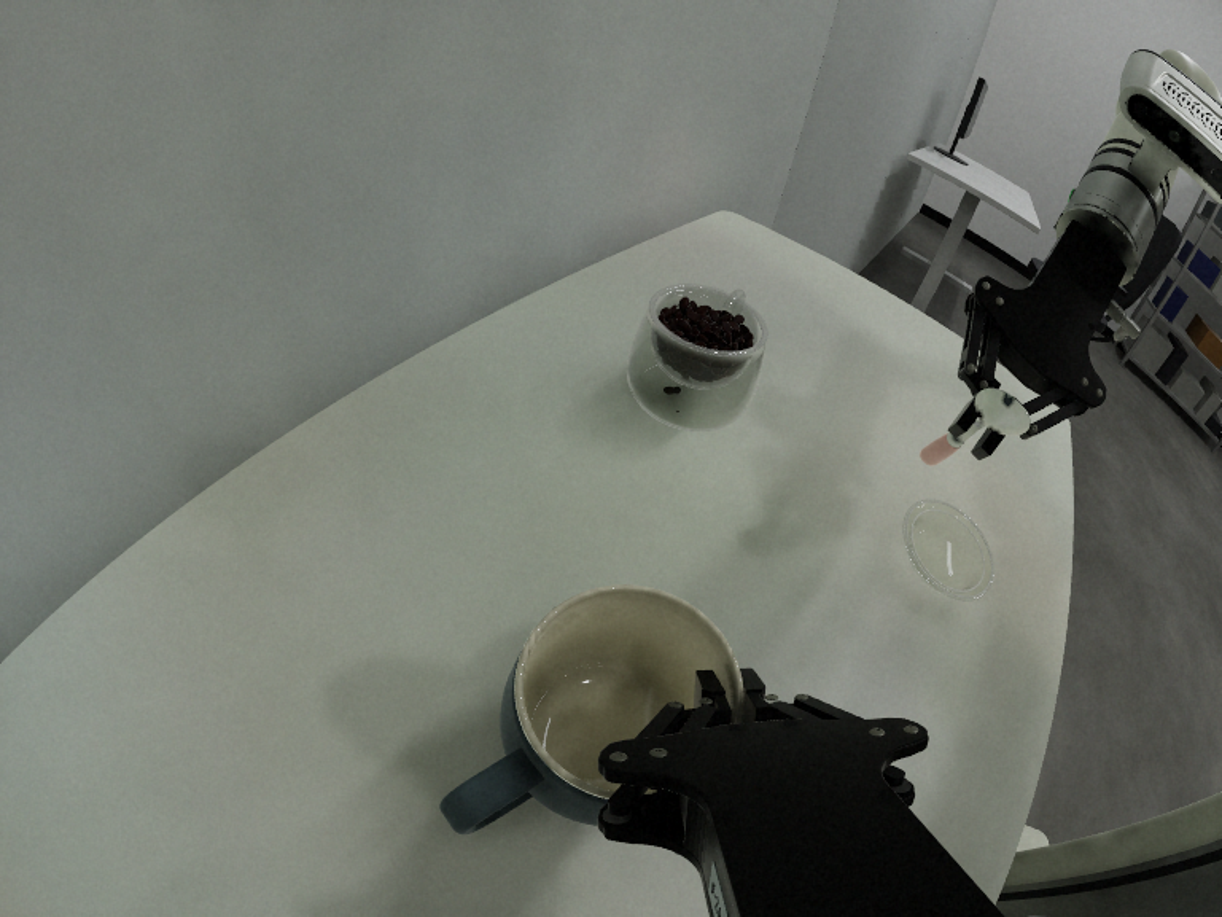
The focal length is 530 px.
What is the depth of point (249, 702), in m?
0.229
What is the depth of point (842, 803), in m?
0.089
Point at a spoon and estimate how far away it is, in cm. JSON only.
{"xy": [1000, 408], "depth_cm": 17.6}
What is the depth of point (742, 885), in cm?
6.7
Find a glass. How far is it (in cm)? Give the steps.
Location: (680, 382)
Edges: (632, 345), (761, 369)
Apparent size = √((761 − 632)² + (369 − 345)²) = 131 px
Actual size ≈ 9.8 cm
Distance from the camera = focal length × actual size / apparent size = 530 × 9.8 / 131 = 39.6 cm
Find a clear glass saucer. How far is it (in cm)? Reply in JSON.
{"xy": [952, 556], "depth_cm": 35.9}
